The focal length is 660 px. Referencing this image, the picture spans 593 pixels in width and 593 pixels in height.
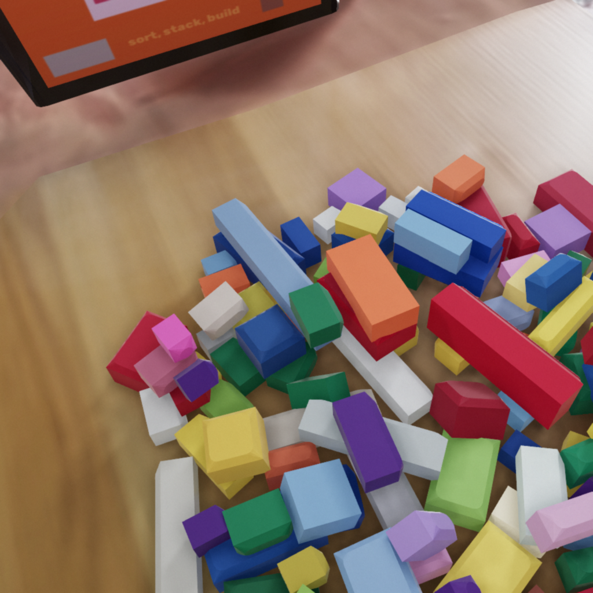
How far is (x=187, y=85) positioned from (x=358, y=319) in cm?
18.2

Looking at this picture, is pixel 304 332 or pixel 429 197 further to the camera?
pixel 429 197

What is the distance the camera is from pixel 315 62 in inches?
13.08

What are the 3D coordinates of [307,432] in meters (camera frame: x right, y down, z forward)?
(0.003, 0.038, 0.187)

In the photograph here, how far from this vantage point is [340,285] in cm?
21.1

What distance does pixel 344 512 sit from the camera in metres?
0.171

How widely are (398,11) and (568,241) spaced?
0.187 m

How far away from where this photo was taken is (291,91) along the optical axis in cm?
32.0

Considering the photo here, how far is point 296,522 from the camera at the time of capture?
17.3cm

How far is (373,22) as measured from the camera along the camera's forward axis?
349 mm

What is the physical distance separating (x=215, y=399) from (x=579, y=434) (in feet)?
0.355

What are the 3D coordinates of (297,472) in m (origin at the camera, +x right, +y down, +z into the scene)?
(0.000, 0.047, 0.177)

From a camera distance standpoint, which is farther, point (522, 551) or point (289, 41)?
point (289, 41)

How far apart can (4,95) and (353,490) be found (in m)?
0.272

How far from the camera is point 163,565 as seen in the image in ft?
0.581

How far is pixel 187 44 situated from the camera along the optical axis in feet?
1.083

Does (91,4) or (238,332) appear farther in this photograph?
(91,4)
